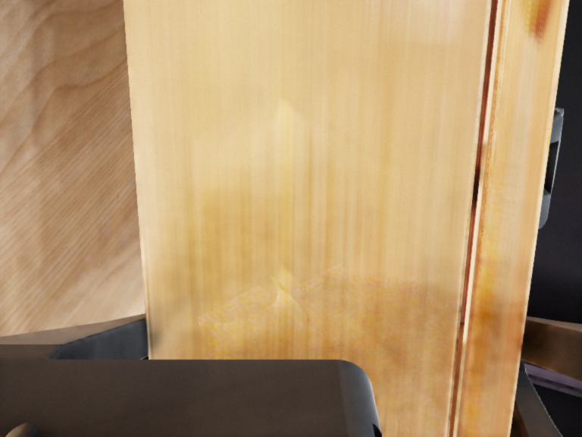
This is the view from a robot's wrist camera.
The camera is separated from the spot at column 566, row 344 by 13.9 cm.
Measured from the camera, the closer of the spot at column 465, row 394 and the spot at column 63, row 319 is the spot at column 465, row 394.
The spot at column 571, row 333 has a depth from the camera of 13.7 cm.
